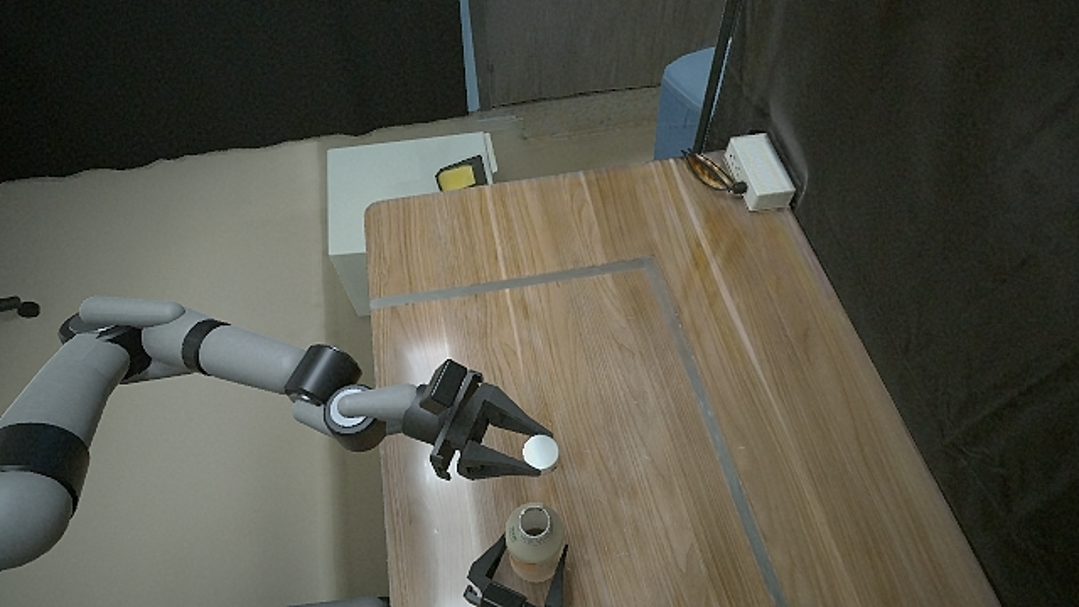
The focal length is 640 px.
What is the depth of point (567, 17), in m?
2.262
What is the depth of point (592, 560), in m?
0.812
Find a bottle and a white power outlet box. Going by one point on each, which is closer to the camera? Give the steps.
Bottle: pixel (536, 543), depth ≈ 66.7 cm
White power outlet box: pixel (774, 184), depth ≈ 108.4 cm
Comparison: 66.7 < 108.4
Answer: bottle
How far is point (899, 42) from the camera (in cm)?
77.6
